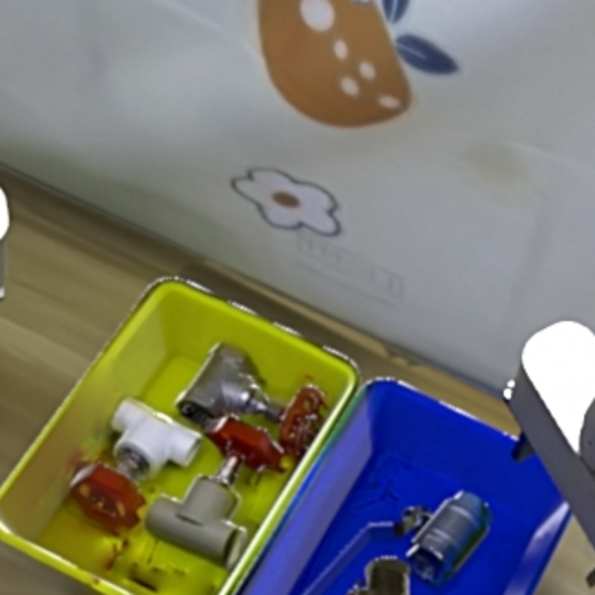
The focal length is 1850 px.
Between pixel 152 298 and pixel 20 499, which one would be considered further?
pixel 152 298

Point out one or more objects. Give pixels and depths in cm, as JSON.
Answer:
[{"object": "grey plastic stop valve", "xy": [201, 513], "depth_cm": 136.6}, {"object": "grey tee stop valve", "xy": [210, 402], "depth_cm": 142.0}, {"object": "metal ball valve", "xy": [433, 561], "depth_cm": 135.9}, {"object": "white stop valve", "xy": [114, 506], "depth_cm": 136.8}]

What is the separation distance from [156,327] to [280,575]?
0.23 metres

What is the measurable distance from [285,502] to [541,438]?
22.4cm

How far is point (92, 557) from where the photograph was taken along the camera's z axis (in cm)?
138.3

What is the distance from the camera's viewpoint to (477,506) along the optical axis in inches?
54.65

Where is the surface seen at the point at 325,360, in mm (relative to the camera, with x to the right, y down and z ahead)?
(22, 48, 1413)

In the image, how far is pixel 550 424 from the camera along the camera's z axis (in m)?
1.16

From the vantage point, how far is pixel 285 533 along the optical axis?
1.33 meters

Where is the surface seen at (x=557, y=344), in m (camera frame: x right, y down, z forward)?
(0.163, 0.029, 1.156)

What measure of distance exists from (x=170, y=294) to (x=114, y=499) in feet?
0.57

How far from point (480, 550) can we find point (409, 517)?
63 mm

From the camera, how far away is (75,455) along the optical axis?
1397 mm

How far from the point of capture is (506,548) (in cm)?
141.2

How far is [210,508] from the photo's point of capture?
1369 millimetres

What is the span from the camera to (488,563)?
140.3 centimetres
